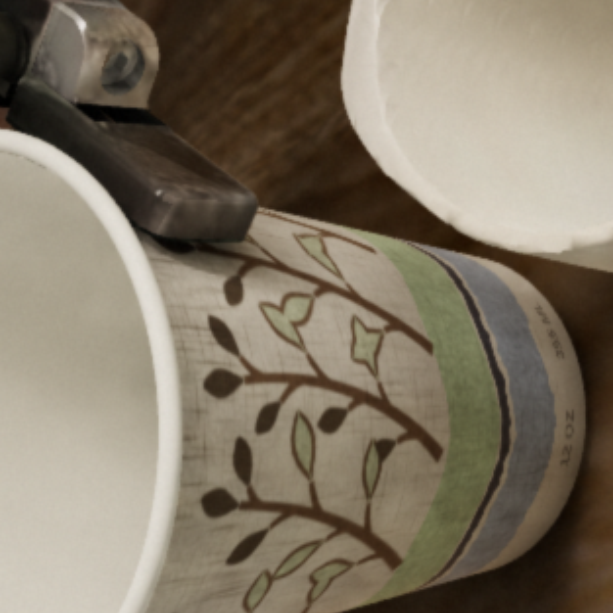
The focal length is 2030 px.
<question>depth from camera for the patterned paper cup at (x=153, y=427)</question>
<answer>around 14.8 inches</answer>
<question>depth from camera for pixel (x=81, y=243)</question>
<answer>around 13.7 inches</answer>
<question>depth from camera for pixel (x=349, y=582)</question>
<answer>around 12.8 inches</answer>
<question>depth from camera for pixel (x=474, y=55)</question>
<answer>around 11.3 inches</answer>
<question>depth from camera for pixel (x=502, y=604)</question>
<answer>around 14.8 inches</answer>
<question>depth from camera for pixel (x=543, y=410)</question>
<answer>around 13.9 inches</answer>
